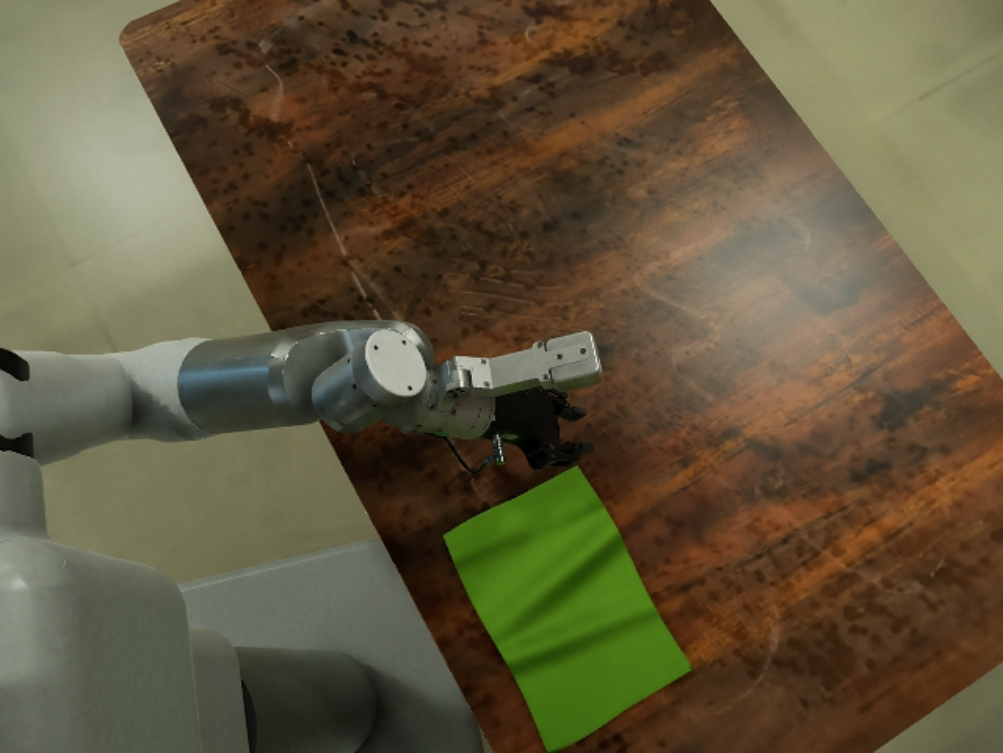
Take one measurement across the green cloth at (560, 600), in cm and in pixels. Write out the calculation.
True span ≈ 24.9 cm
Endpoints: (507, 502), (621, 712)
Span in pixels = √((621 - 507)² + (712 - 502)²) = 239 px
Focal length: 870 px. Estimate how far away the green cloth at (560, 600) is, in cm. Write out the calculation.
Distance = focal length · true span / span in pixels = 870 · 24.9 / 239 = 90.6 cm
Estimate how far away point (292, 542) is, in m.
1.660
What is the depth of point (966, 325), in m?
1.846
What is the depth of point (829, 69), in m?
2.039
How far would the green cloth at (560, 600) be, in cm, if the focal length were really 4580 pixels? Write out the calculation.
Distance = focal length · true span / span in pixels = 4580 · 24.9 / 239 = 477.2 cm
